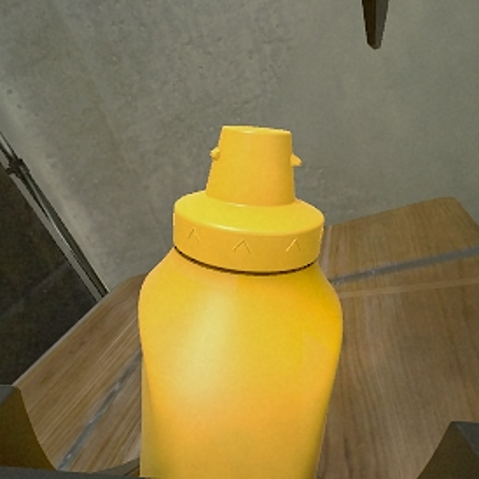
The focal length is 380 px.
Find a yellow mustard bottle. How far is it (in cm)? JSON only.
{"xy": [207, 390], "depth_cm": 7.9}
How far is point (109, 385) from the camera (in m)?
0.51
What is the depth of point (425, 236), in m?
0.56
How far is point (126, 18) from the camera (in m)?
0.70
